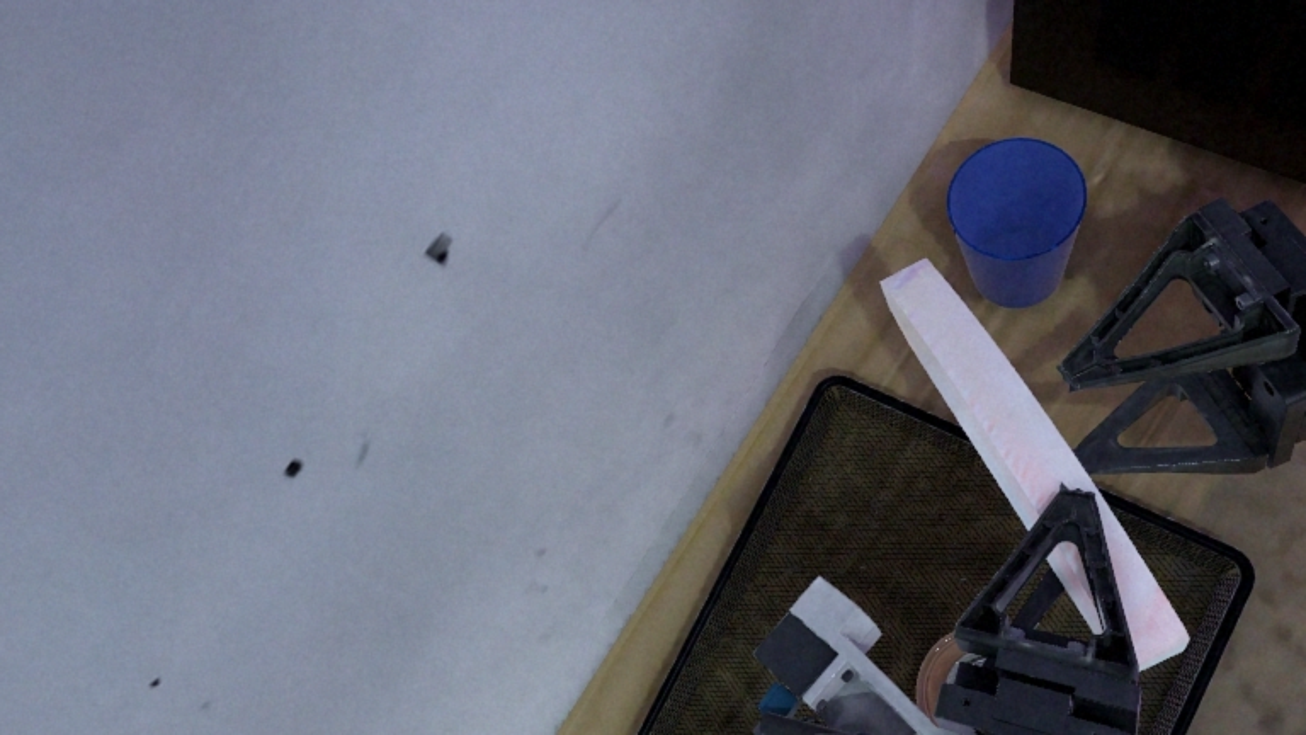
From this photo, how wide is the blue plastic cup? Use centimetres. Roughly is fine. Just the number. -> 7
